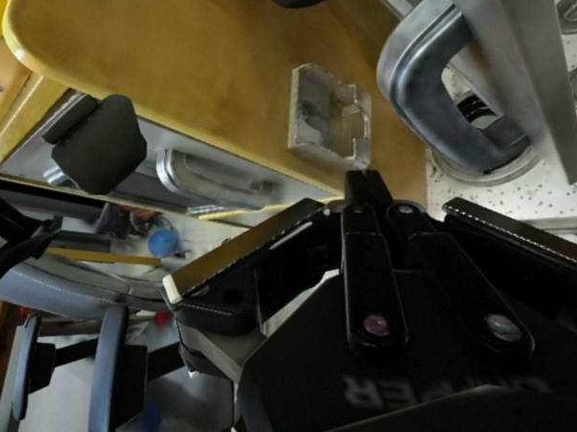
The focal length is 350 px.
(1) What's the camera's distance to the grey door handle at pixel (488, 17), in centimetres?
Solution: 8.0 centimetres
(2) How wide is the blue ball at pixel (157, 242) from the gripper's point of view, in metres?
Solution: 0.159 metres
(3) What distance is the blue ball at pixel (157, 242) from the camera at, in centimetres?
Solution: 184.3 centimetres
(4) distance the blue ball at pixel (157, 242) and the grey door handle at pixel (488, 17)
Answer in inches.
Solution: 75.6 inches
